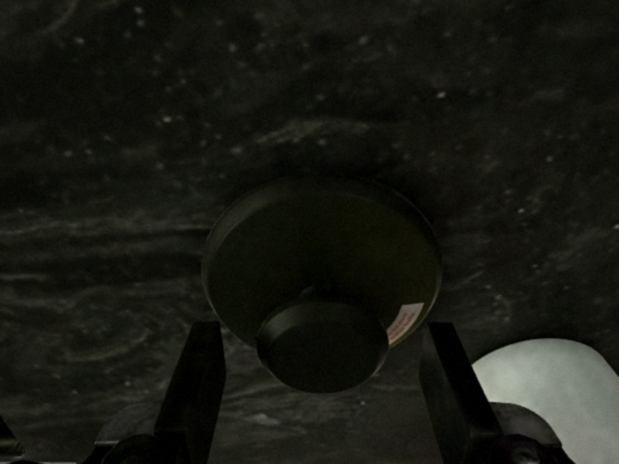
Which is more close to camera, pixel x=530, y=281 or pixel x=574, y=149?
a. pixel x=574, y=149
b. pixel x=530, y=281
a. pixel x=574, y=149
Which is more close to camera, pixel x=381, y=309 or pixel x=260, y=66?
a. pixel x=260, y=66
b. pixel x=381, y=309
a. pixel x=260, y=66
Which is more close to camera, pixel x=247, y=187 or pixel x=179, y=377?
a. pixel x=247, y=187
b. pixel x=179, y=377
b. pixel x=179, y=377
How far away from the viewer does pixel x=293, y=217 sit?
a. 18 centimetres
b. 12 centimetres
b. 12 centimetres
Q: distance between pixel x=260, y=66 and pixel x=293, y=217?
a. 1 centimetre
b. 2 centimetres
c. 3 centimetres
d. 4 centimetres
d. 4 centimetres
How far is pixel x=179, y=377 away from pixel x=247, y=187?
a. 6 centimetres
b. 14 centimetres
a. 6 centimetres
Pixel x=530, y=281 from pixel x=574, y=149, distance?
a. 2 centimetres
b. 5 centimetres
c. 1 centimetre
d. 12 centimetres
b. 5 centimetres
